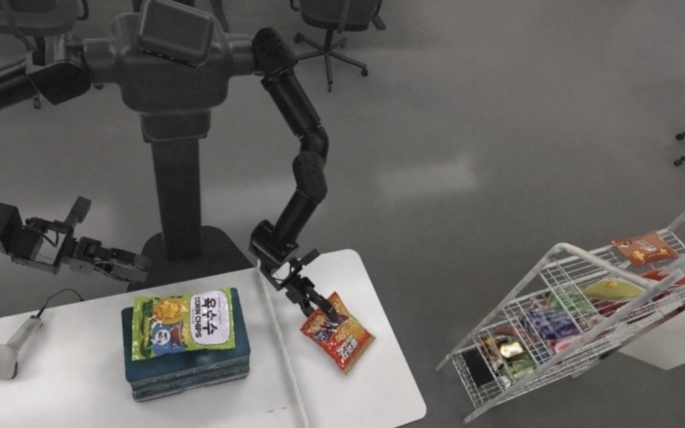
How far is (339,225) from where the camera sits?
2.79 meters

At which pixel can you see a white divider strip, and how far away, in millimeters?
[260,275], 1612 millimeters

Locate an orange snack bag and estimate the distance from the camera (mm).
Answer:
(648,251), 1715 mm

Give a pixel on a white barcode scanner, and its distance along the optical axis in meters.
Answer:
[33,321], 1.348 meters

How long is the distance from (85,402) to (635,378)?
2.49 metres

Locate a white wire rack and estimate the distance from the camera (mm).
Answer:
(632,306), 1325 mm

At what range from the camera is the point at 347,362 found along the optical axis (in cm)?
146.5

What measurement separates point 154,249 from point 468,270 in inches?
64.12

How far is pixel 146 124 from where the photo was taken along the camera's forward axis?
4.287ft

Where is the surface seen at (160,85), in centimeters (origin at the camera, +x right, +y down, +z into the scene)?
(-42.7, -30.1, 117.5)

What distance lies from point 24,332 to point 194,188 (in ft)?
2.28

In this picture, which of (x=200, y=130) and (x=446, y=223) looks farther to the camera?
(x=446, y=223)

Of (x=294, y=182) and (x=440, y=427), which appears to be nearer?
(x=440, y=427)

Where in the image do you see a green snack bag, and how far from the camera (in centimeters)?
(170,333), 122.1 centimeters

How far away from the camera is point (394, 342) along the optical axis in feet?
5.14

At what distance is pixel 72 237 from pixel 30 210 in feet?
5.48

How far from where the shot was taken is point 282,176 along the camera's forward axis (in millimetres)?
2942

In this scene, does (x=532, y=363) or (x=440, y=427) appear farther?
(x=440, y=427)

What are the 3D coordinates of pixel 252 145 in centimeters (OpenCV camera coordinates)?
(-54.9, -41.9, 305.5)

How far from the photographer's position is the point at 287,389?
1.41 metres

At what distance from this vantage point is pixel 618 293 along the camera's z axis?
142.7cm

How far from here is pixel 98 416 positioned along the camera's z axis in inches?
50.34
